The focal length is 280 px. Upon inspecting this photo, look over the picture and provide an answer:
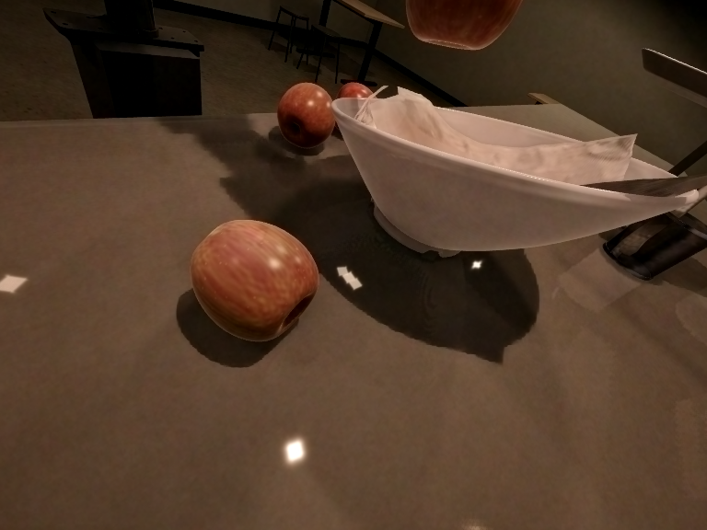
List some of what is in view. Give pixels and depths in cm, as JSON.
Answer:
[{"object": "red apple", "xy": [318, 120], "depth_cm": 35.6}, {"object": "black cup", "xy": [675, 245], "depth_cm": 44.4}, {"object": "white bowl", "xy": [430, 216], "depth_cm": 23.1}]

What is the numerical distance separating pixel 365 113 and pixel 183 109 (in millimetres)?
461

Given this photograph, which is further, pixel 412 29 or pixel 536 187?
pixel 412 29

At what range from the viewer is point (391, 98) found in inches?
15.05

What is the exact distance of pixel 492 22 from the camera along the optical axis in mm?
182

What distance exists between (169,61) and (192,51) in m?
0.069

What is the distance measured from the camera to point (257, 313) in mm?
156

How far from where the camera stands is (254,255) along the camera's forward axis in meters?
0.157

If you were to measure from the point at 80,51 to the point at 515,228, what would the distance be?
0.680 meters

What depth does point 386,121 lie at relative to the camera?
37.6cm

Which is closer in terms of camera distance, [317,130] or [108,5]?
[317,130]

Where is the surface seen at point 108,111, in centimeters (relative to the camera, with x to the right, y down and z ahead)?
(-41.5, -26.0, 48.0)

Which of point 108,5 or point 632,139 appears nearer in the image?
point 632,139

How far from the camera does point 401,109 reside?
0.389 m

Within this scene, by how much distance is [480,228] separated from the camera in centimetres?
21.6

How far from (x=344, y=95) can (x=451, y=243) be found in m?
0.299

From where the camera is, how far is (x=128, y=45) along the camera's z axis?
0.436 m

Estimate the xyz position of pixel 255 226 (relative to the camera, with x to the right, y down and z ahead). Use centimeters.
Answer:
(-5.9, -2.3, 17.1)
